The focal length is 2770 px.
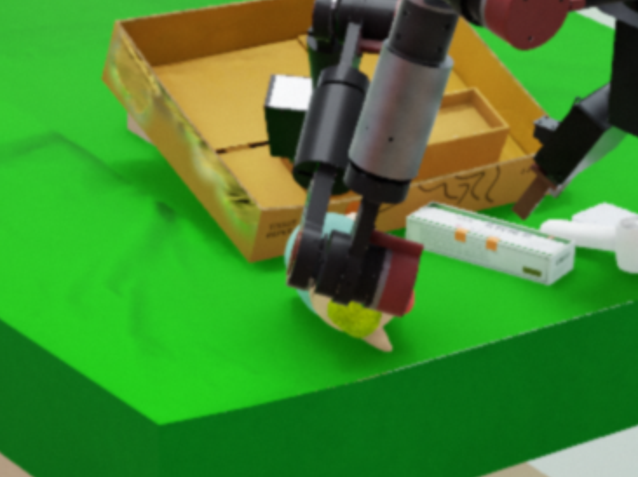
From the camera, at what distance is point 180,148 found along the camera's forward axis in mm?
3155

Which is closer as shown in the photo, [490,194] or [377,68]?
[377,68]

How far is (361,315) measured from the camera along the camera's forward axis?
2.837m

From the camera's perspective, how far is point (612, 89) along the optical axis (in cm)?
266.4

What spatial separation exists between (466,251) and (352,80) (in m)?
0.509

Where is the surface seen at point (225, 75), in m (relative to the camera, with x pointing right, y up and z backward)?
(-0.112, 0.195, -3.323)

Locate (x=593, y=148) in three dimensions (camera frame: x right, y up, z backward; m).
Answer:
(0.292, 0.096, -2.945)

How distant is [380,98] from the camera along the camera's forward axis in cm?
248.4

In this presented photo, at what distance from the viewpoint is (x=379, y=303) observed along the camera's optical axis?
2.558 m

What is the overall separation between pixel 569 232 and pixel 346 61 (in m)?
0.566

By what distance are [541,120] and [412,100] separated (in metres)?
0.580

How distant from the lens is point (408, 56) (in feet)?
8.100

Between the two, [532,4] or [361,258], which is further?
[361,258]

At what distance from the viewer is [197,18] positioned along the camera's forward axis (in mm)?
3295

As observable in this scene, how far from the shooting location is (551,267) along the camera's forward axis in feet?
10.033

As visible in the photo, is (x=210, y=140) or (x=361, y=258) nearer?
(x=361, y=258)

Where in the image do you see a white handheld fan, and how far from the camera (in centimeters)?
(633, 235), 307.4 centimeters

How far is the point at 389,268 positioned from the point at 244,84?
81.3 centimetres
